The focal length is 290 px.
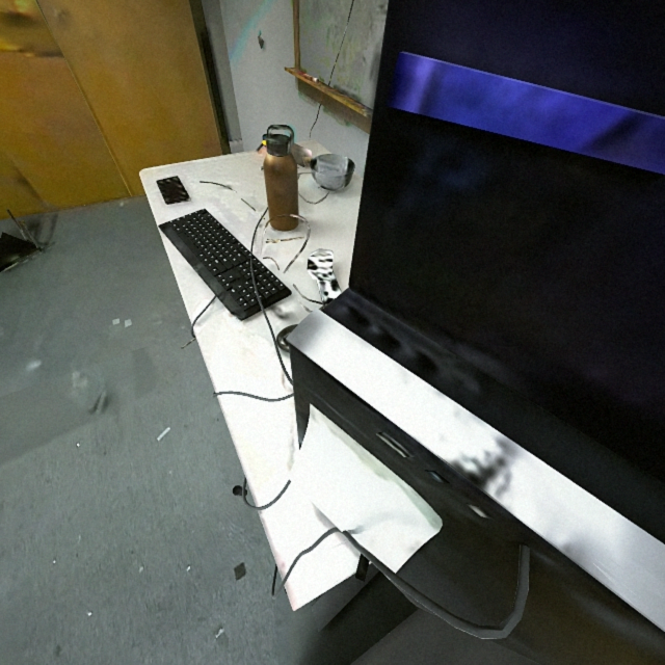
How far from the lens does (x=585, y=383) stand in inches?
3.43

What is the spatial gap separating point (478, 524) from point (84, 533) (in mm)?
1359

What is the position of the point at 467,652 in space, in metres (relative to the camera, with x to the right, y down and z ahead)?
(0.235, 0.558, 0.506)

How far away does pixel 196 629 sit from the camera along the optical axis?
840 millimetres

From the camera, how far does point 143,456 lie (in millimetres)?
1111

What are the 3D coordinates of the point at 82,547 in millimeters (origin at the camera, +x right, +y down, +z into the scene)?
(-808, 694, 937)

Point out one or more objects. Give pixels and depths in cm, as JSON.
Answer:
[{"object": "keyboard", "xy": [197, 228], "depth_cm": 81.9}, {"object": "water bottle", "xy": [278, 198], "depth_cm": 77.9}]

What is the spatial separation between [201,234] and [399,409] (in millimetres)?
851

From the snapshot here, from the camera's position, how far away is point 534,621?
12.4cm

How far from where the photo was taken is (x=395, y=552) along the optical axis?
15.4 centimetres

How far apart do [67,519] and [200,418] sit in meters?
0.50

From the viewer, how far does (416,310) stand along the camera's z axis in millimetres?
114

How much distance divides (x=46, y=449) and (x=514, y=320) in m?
1.60

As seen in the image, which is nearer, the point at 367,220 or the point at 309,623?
the point at 367,220

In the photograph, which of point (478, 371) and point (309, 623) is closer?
point (478, 371)

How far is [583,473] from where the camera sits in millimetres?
93

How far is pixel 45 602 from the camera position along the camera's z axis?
855 mm

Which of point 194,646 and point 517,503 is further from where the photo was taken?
point 194,646
